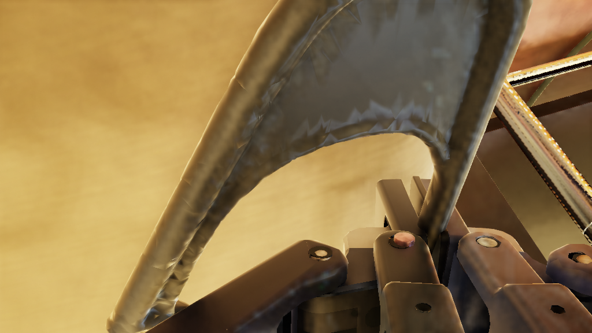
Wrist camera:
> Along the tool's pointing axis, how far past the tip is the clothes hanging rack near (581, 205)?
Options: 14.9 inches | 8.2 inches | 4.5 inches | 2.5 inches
8.2 inches
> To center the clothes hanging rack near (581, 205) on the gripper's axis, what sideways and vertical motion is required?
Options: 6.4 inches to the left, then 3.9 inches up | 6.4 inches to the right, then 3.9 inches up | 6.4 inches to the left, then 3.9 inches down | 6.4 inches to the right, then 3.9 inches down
6.4 inches to the right, then 3.9 inches down
